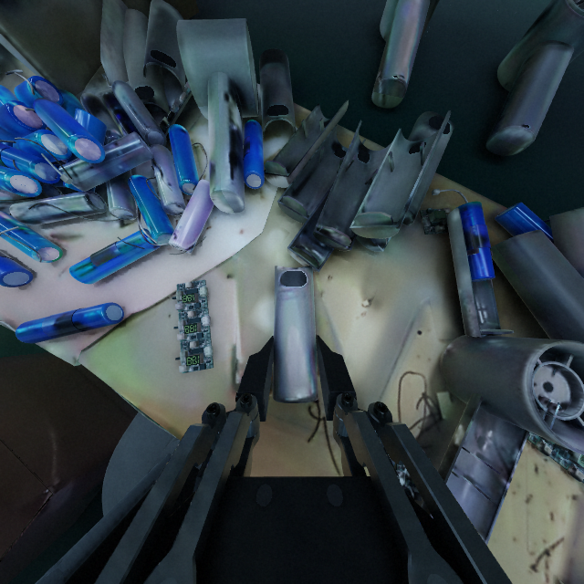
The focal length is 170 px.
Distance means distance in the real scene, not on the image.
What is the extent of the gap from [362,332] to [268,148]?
8.00 inches

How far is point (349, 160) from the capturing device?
0.147m

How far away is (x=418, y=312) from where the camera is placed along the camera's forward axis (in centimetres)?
15.0

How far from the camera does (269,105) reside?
6.53 inches

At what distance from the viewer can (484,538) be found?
9.9 cm

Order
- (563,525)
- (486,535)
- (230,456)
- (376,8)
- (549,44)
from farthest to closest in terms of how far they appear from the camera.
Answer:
1. (376,8)
2. (549,44)
3. (563,525)
4. (486,535)
5. (230,456)

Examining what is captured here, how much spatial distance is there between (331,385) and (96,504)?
129.3 cm

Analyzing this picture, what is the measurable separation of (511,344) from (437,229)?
0.103 metres

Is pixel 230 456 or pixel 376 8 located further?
pixel 376 8

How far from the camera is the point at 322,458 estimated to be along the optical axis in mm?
130

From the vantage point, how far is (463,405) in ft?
0.449

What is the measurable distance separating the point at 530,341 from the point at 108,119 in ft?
1.233

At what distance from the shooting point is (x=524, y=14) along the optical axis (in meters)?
0.225

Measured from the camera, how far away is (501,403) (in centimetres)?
10.3

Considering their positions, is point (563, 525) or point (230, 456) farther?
point (563, 525)

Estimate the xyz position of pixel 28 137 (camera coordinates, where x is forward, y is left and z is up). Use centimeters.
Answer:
(13.4, 20.2, 11.9)

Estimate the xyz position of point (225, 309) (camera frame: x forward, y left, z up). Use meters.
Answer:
(0.151, 0.057, -0.015)
